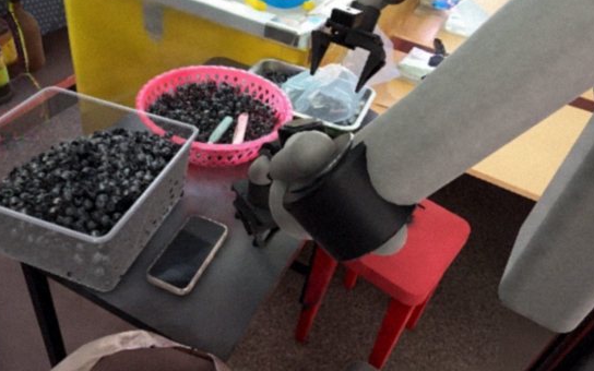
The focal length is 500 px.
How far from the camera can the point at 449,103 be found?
32.2cm

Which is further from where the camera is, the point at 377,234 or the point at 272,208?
the point at 272,208

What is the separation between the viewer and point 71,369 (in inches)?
24.07

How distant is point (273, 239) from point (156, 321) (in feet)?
0.817

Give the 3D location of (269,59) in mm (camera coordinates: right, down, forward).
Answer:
(-74, -331, 1313)

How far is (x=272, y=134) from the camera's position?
93.9cm

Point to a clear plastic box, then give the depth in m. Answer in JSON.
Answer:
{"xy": [54, 105], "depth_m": 0.899}

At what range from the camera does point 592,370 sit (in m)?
0.661

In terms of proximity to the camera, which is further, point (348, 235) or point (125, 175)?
point (125, 175)

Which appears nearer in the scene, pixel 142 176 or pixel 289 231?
pixel 289 231

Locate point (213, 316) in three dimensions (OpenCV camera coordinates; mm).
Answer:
(-124, 195, 742)

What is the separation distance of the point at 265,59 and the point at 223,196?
51.4 centimetres

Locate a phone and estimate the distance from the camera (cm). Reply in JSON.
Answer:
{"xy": [210, 235], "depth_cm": 84.6}

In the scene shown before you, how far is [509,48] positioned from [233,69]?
0.864 metres

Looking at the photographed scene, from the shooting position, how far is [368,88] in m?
1.258

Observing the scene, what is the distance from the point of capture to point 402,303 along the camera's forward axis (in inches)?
48.31

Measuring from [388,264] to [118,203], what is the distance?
0.716m

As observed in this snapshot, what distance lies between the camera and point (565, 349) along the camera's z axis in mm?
720

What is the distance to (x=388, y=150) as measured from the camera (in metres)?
0.339
